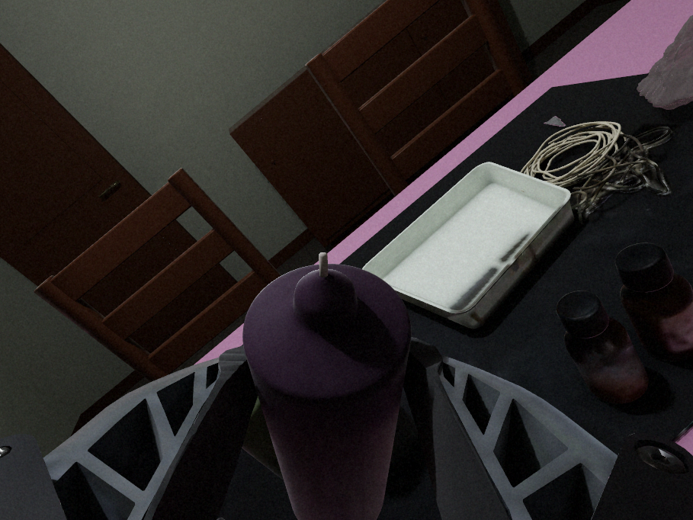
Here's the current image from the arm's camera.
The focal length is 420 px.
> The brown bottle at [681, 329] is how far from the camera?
21.2 centimeters
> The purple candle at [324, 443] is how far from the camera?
9.7 centimeters
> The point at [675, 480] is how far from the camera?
5.2 centimeters
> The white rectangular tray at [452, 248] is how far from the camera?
41.6 centimeters
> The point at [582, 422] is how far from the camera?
23.2 centimeters
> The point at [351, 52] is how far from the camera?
83.5 centimeters
